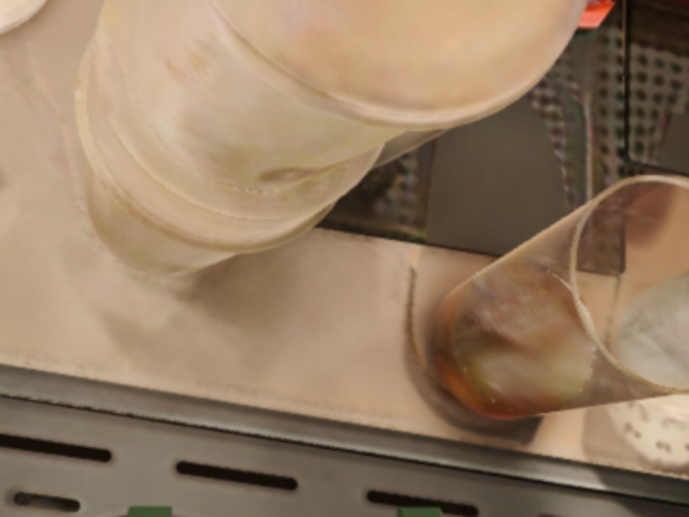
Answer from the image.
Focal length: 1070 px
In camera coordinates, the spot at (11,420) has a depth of 348 mm.
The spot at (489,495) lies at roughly 404 mm from the camera.
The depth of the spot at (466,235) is 426 mm.
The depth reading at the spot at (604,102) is 467 mm.
